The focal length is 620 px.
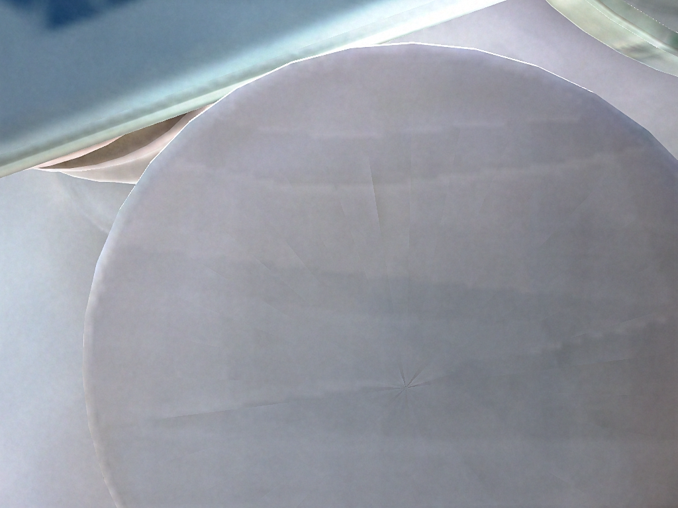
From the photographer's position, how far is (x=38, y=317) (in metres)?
0.246

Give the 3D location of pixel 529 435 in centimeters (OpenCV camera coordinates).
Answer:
(1.8, 1.7, 6.0)

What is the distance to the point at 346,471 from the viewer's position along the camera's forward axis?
6.1 cm

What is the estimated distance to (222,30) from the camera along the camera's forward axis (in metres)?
0.096

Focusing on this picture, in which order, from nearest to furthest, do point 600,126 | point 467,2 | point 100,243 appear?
point 600,126, point 467,2, point 100,243

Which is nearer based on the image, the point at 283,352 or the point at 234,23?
the point at 283,352

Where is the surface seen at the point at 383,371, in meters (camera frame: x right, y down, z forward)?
(0.004, 0.011, 0.060)

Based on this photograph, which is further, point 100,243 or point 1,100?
point 100,243

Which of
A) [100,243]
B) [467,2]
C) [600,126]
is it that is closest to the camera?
[600,126]

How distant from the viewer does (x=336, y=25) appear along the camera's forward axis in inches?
3.72

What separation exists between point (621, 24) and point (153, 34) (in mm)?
106

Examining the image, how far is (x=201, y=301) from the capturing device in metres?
0.061

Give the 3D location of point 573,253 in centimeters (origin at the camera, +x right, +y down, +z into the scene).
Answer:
(2.2, 0.0, 5.7)

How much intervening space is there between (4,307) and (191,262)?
8.72 inches

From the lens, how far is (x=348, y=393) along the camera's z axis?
60 mm

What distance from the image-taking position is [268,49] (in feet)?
0.313

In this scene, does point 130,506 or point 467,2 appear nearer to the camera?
point 130,506

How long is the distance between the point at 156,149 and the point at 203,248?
110mm

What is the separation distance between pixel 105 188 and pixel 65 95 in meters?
0.149

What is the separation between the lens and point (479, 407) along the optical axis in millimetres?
60

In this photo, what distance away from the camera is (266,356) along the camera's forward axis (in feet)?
0.199

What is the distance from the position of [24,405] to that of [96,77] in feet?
0.648
